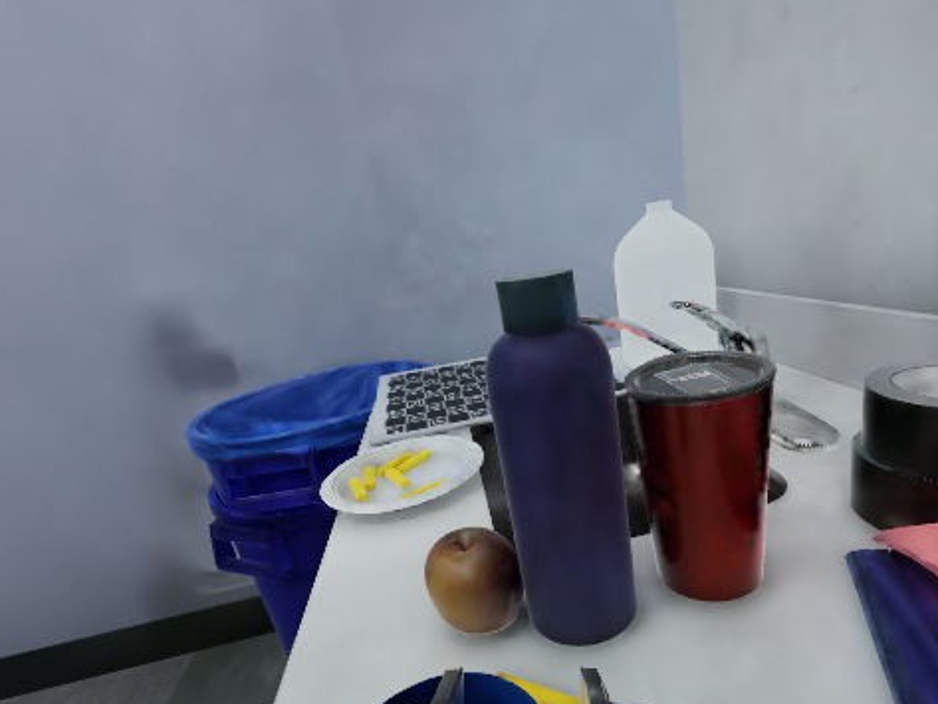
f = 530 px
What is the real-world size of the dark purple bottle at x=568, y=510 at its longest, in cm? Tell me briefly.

Probably 22.2 cm.

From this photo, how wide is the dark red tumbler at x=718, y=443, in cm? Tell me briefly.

roughly 7.4 cm

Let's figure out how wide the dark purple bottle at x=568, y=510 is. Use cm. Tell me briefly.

That'd be about 6.8 cm.

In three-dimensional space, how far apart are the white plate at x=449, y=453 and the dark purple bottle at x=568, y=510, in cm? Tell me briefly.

roughly 36.9 cm

